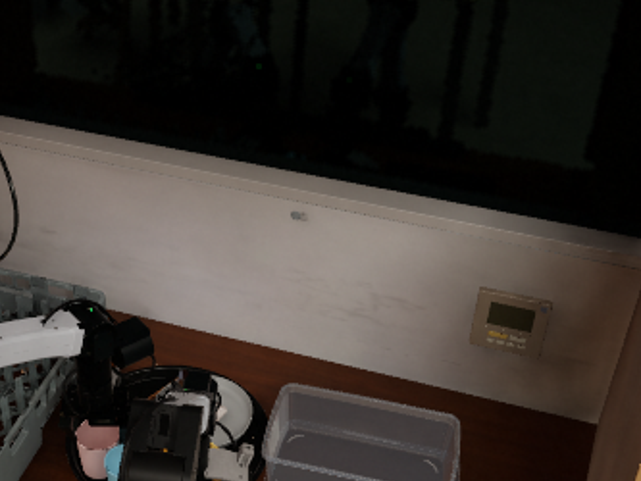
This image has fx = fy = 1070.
Which sits in front relative to the camera, the point at (453,399) or the point at (486,64)? -> the point at (486,64)
Which sits in front relative to the camera, the point at (424,403) or the point at (349,31)? -> the point at (349,31)
Tell me how far into the scene the point at (33,174) sits, measured from the camera. -> 2.03 m
Give me the range from the camera to the clear plastic bin located at (368,443). -> 1.93 m
What's the distance from my viewpoint to the point at (62,212)? -> 2.07 m
The point at (349,31) from the point at (226,370), distance? -> 0.71 m
What's the z-distance of the point at (226,370) from the camera? -> 2.06 m
